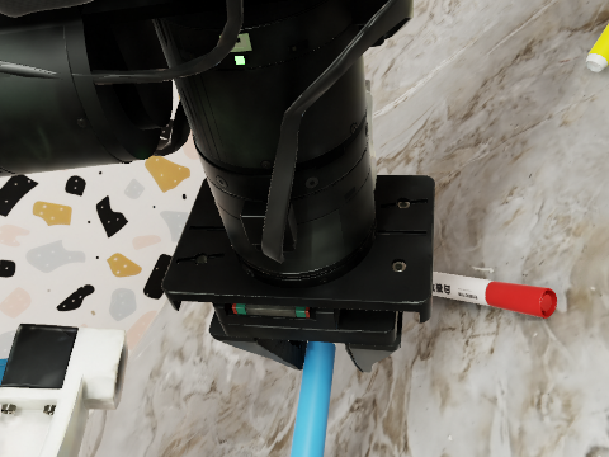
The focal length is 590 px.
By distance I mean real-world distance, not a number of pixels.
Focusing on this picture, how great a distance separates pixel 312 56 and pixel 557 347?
0.792 ft

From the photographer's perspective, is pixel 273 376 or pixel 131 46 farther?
pixel 273 376

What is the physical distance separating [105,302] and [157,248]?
8.7 centimetres

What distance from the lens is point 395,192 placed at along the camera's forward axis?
24.1 cm

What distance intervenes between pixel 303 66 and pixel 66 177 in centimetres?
58.2

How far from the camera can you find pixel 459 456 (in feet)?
1.066

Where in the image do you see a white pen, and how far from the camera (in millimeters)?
(462, 283), 368 millimeters

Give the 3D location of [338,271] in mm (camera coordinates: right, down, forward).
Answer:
(12, 15, 213)

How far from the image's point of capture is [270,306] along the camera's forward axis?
0.727ft

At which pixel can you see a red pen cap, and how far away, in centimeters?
(513, 300), 33.6 centimeters

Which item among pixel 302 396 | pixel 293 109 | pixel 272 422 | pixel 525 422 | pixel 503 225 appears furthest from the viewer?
pixel 272 422

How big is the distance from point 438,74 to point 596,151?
21.1 cm

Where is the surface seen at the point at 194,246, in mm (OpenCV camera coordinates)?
(-43, 7, 237)

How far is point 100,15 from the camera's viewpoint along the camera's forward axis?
148mm

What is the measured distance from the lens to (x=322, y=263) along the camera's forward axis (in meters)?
0.207

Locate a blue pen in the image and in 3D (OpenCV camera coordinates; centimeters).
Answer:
(315,366), at (0.5, 6.7, 28.8)

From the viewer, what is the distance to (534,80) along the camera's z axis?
0.448 m

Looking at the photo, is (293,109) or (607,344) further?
(607,344)

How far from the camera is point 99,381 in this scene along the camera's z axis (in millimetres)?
255

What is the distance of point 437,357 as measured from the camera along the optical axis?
1.223ft
